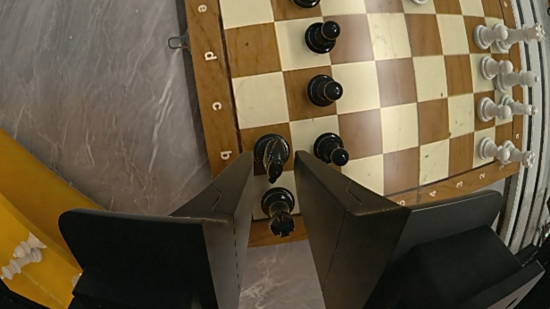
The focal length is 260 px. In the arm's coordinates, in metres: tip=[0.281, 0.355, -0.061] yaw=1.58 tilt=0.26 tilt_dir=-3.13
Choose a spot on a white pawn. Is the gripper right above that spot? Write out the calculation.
White pawn: at (486, 62)
Where the gripper would land: (271, 154)
Offset right in the picture ≈ 0.143 m
Offset up in the picture ≈ 0.051 m
Picture right, in the arm's axes = (cos(yaw), sin(yaw)) = (cos(1.58), sin(1.58)) = (-0.009, 1.000)
Picture up, in the arm's axes = (-sin(yaw), cos(yaw)) = (-1.000, -0.009)
Move = offset right × picture right + offset up × picture up = 0.143 × (-0.009, 1.000) + 0.051 × (-1.000, -0.009) = (-0.052, 0.143) m
Goal = tip + move = (0.281, 0.355) + (-0.052, 0.143) = (0.229, 0.498) m
Distance to move = √((-0.052)² + 0.143²) = 0.152 m
Lined up (within 0.02 m)? 0.152 ≥ 0.02, so no
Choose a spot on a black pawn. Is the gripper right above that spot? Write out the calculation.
Black pawn: at (328, 95)
Where the gripper would land: (271, 154)
Offset right in the picture ≈ 0.023 m
Offset up in the picture ≈ 0.029 m
Picture right, in the arm's axes = (cos(yaw), sin(yaw)) = (cos(1.58), sin(1.58)) = (-0.009, 1.000)
Picture up, in the arm's axes = (-sin(yaw), cos(yaw)) = (-1.000, -0.009)
Move = offset right × picture right + offset up × picture up = 0.023 × (-0.009, 1.000) + 0.029 × (-1.000, -0.009) = (-0.029, 0.023) m
Goal = tip + move = (0.281, 0.355) + (-0.029, 0.023) = (0.252, 0.378) m
Distance to move = √((-0.029)² + 0.023²) = 0.037 m
Lined up (within 0.02 m)? 0.037 ≥ 0.02, so no
